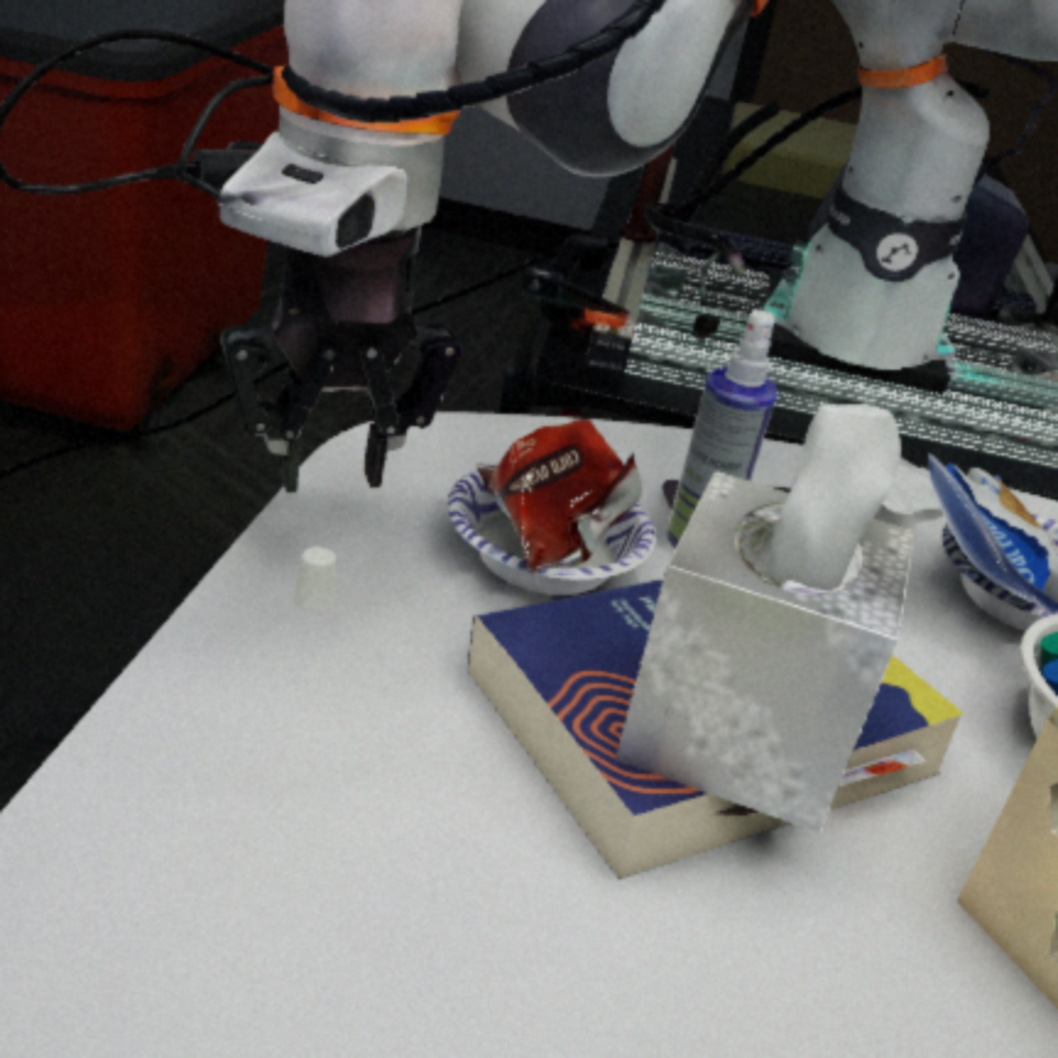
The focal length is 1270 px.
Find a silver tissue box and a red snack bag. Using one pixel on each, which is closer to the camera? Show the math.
Silver tissue box: pixel (777, 682), depth ~ 63.1 cm
Red snack bag: pixel (554, 491), depth ~ 86.1 cm
Comparison: 63.1 < 86.1
Answer: silver tissue box
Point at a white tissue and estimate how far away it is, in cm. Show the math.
Position in the image: (836, 468)
Edges: (807, 587), (868, 404)
Apparent span = sqrt((868 - 807)**2 + (587 - 404)**2) = 193 px
Actual span ~ 9.3 cm
Depth = focal length * actual span / apparent span = 1270 * 9.3 / 193 = 61.2 cm
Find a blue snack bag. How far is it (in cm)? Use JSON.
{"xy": [971, 520], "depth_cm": 89.0}
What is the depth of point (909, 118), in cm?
107.5
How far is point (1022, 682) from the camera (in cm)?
88.8
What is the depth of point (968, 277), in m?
1.376
